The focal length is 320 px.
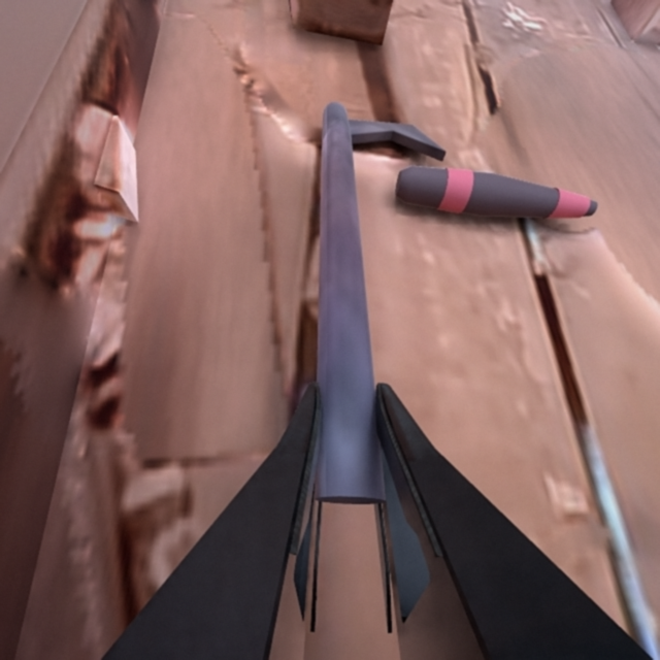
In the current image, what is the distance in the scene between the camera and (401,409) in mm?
90

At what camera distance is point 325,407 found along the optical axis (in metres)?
0.096

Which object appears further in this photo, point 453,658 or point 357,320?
point 357,320

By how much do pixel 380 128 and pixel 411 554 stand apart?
269 mm

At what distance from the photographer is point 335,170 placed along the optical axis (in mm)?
176

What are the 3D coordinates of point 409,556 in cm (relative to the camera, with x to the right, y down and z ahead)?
(2.1, 6.0, 8.4)

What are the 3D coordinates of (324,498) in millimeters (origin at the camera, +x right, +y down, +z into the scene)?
(-2, 45, 85)

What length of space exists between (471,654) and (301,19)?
1.407 ft

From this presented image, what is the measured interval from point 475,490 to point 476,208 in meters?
0.205

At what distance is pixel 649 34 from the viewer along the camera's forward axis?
364 mm

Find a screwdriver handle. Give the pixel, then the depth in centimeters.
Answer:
[451, 182], 20.8 centimeters

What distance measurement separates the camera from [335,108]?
0.230 metres

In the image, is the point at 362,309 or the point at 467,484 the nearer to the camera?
the point at 467,484

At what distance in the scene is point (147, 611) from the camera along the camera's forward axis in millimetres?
41

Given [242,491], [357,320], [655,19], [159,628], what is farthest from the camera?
[655,19]

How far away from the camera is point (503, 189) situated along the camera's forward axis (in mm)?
208

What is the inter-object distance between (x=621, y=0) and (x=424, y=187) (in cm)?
46.5

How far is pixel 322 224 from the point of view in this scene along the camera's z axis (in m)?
0.155
